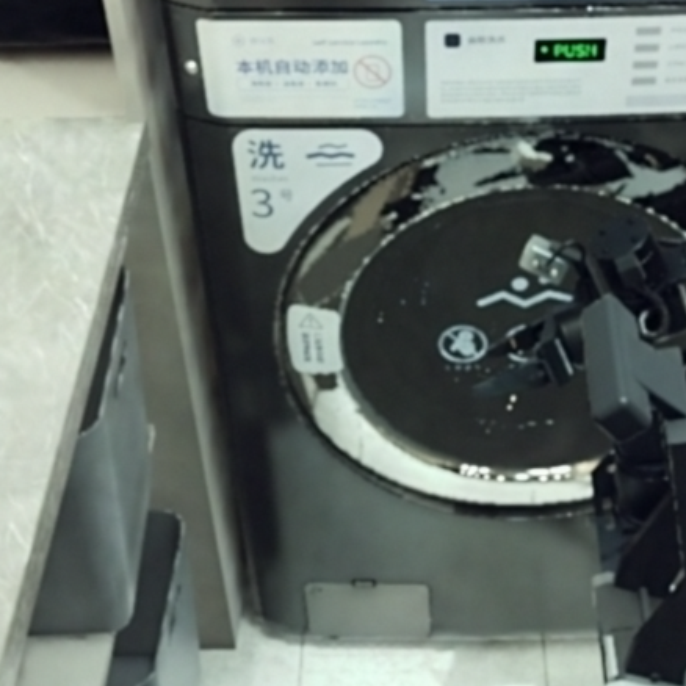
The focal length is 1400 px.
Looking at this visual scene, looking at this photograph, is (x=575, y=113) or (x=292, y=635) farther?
(x=292, y=635)

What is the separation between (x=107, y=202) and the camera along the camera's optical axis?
1278 millimetres

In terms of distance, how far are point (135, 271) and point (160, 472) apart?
314 mm

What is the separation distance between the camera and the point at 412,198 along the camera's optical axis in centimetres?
141.7

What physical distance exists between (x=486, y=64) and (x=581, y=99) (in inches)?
3.96

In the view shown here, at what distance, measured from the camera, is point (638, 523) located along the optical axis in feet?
4.726

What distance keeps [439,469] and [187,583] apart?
0.334 metres

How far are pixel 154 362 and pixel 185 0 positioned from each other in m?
0.456

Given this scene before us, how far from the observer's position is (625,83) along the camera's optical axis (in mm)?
1310

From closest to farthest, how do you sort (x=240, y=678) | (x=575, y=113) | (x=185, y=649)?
(x=575, y=113)
(x=185, y=649)
(x=240, y=678)

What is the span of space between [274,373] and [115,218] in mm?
386

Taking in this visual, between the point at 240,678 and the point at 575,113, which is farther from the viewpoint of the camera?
the point at 240,678

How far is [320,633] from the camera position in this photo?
1.916 metres

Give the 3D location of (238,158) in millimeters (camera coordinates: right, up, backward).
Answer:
(-104, 184, -1396)

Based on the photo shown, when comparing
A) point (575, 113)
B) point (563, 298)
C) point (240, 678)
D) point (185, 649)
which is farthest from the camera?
point (240, 678)

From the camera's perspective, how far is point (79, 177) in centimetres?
131.0

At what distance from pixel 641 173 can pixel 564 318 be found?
193mm

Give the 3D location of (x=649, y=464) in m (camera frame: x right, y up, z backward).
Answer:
(0.307, -0.122, -1.391)

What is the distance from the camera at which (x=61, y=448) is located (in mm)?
1065

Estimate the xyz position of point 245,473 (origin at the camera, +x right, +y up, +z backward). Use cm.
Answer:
(-12.0, -16.0, -173.1)

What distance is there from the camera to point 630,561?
3.546 feet

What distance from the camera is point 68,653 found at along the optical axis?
56.04 inches

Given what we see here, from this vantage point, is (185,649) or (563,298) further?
(185,649)
